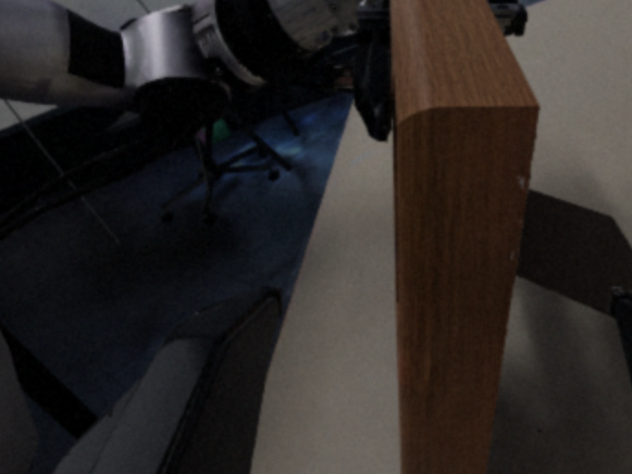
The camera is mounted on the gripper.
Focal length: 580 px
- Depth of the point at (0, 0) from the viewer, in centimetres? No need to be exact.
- Roughly 37 centimetres.
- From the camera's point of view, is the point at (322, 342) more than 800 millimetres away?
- nope
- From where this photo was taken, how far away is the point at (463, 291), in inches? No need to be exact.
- It's roughly 5 inches from the lens.
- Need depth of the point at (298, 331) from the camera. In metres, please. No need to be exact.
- Close to 0.41 metres.
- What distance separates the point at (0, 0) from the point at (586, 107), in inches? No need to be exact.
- That's roughly 17 inches.
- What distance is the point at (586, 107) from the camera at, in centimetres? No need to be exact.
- Around 48 centimetres.
